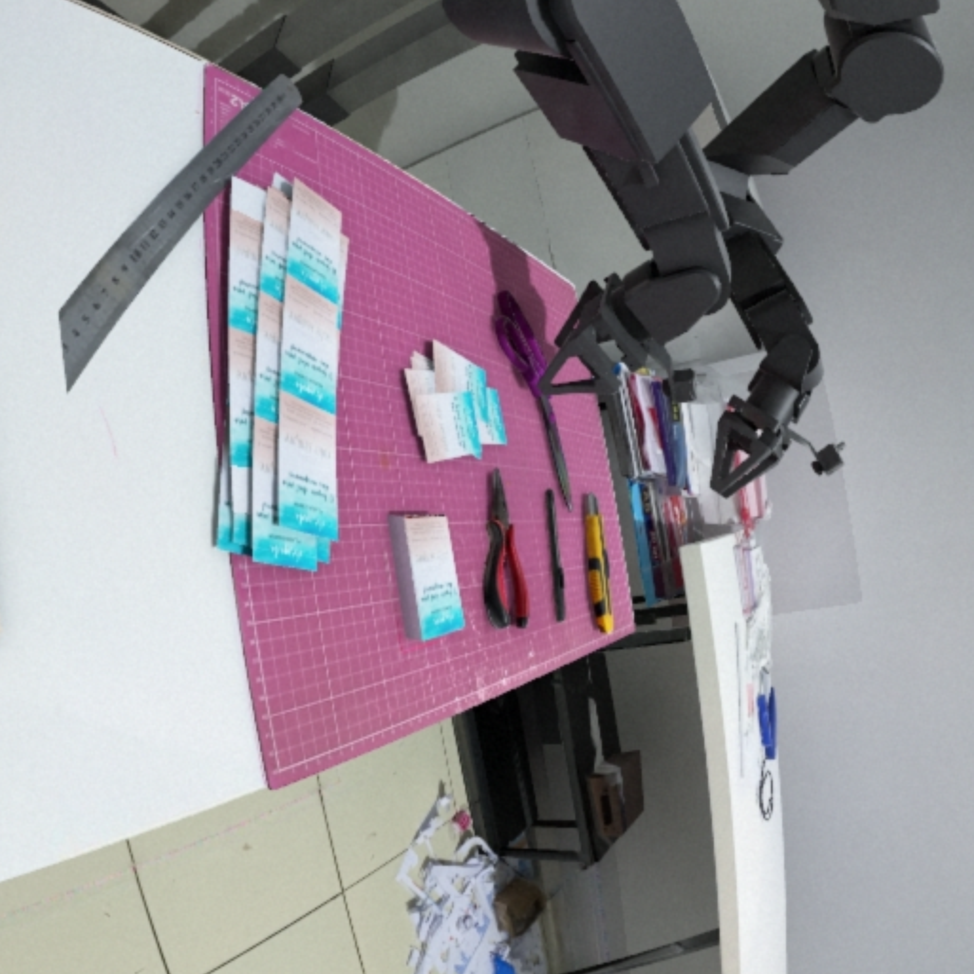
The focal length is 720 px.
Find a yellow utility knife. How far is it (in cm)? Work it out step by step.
Position in the image: (597, 581)
Opposite edges: (593, 494), (603, 634)
Apparent size = √((603 − 593)² + (634 − 494)²) = 140 px
Physical size ≈ 15.4 cm
Depth = focal length × physical size ÷ apparent size = 720 × 15.4 ÷ 140 = 79.2 cm
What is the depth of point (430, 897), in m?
1.636
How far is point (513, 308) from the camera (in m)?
0.697
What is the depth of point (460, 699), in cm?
51.7
